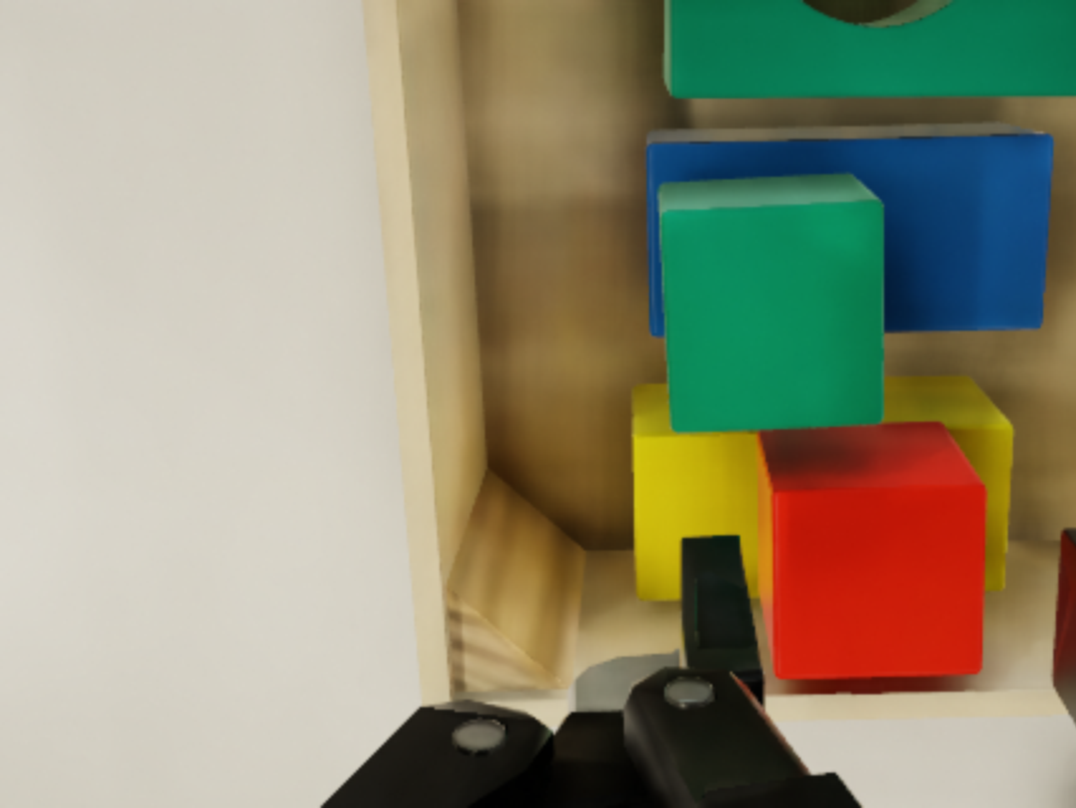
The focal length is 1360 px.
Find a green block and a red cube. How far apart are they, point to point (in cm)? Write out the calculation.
Green block: at (733, 316), depth ≈ 17.9 cm
Red cube: at (908, 604), depth ≈ 19.0 cm
Difference in the image plane ≈ 4.7 cm
Depth difference = 19.0 − 17.9 = 1.1 cm
Straight-line distance = √(difference in the image plane² + depth difference²) = √(4.7² + 1.1²) = 4.8 cm
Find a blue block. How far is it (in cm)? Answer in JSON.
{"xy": [963, 185], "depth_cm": 20.2}
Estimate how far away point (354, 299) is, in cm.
24.3
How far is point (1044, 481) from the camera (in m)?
0.248
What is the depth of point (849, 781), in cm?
27.1
